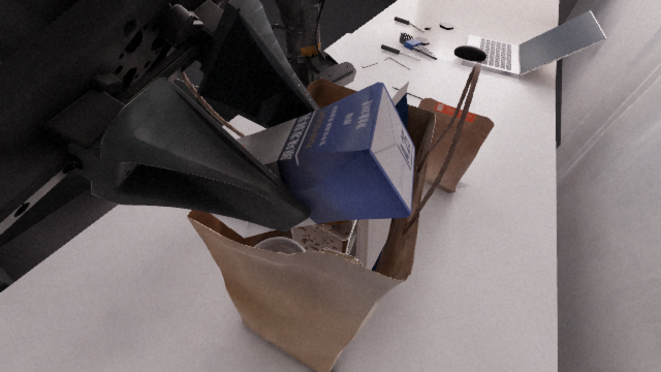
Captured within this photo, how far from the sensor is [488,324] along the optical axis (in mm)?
395

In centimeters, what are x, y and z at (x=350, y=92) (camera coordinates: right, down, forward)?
(2.2, -10.0, 29.8)

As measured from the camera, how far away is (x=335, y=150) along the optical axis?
97mm

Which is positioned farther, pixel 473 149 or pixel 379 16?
pixel 379 16

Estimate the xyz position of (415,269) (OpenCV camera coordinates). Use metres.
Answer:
(0.136, 0.132, 0.444)

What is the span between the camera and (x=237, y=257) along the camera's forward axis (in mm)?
203

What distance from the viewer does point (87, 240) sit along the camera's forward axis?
44.5cm

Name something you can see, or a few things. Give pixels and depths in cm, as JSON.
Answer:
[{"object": "black mouse", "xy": [474, 56], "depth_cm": 89.7}, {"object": "brown paper bag", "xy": [320, 296], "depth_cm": 21.0}, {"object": "laptop", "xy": [551, 41], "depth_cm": 89.0}]

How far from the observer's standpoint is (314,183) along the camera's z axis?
10.4cm

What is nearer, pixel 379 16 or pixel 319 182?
pixel 319 182

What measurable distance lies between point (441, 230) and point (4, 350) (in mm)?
629

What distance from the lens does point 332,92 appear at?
1.012 ft

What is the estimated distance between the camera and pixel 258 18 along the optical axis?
12.1cm

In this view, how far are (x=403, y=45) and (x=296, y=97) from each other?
3.315ft

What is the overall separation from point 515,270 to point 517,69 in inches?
28.79

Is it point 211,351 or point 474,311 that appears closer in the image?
point 211,351

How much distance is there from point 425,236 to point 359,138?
432 millimetres

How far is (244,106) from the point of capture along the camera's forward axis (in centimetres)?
14.5
